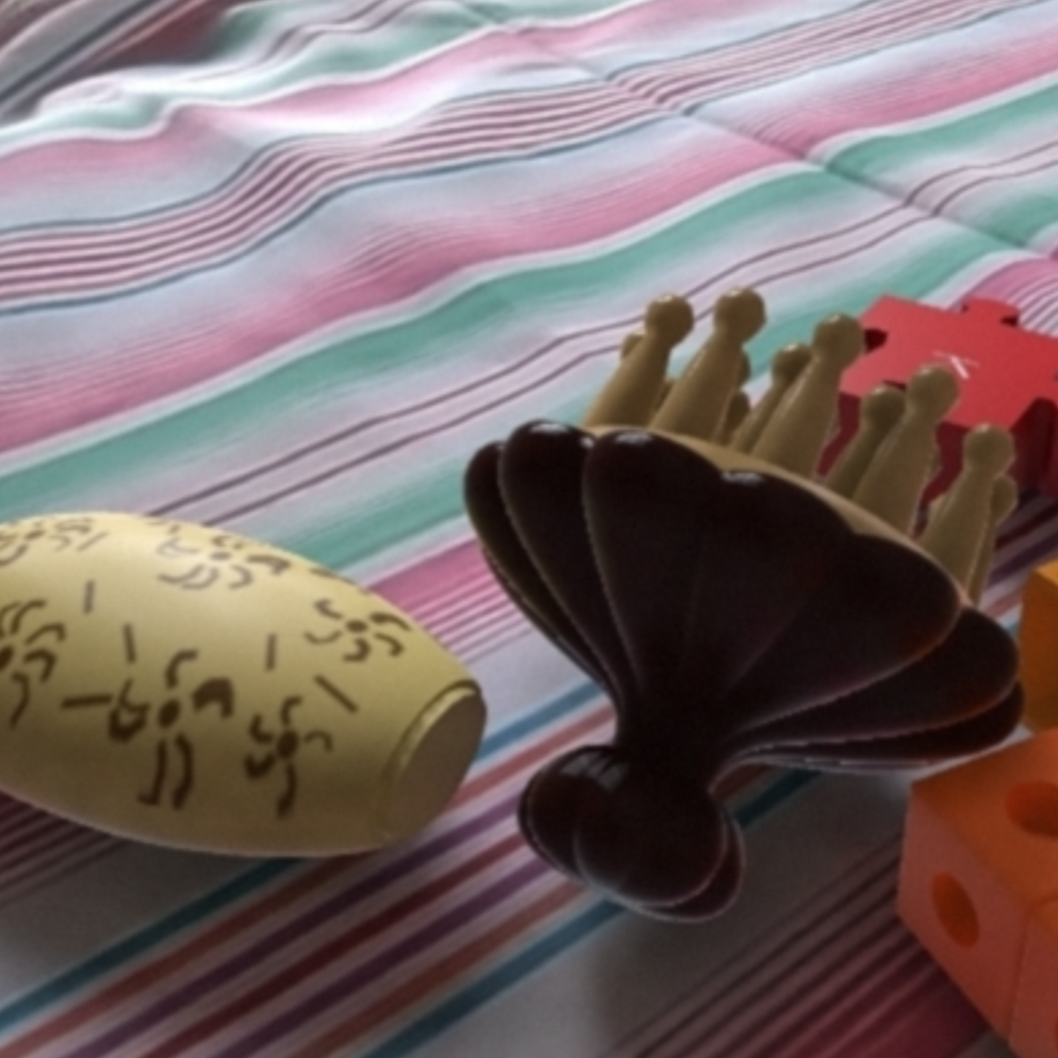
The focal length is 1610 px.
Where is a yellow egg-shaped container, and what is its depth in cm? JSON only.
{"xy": [327, 741], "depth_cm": 17.3}
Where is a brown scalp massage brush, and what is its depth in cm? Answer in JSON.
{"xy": [643, 586], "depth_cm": 16.1}
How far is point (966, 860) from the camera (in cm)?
16.4
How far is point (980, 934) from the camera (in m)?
0.165
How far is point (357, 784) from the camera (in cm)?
17.2
